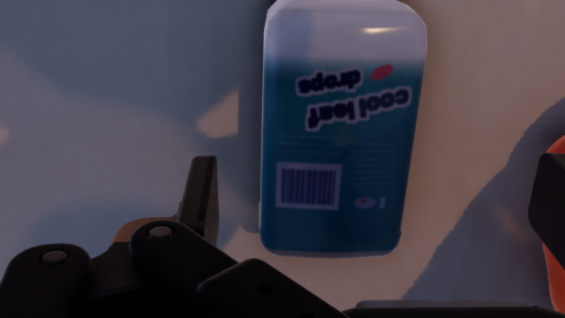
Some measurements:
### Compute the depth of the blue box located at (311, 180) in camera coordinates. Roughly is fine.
Roughly 23 centimeters

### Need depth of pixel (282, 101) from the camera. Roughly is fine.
Roughly 21 centimeters

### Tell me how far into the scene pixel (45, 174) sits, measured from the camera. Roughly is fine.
Roughly 26 centimeters

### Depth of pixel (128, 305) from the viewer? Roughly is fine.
Roughly 11 centimeters

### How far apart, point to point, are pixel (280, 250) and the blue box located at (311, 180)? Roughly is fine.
Roughly 3 centimeters

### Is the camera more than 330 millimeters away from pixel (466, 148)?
No

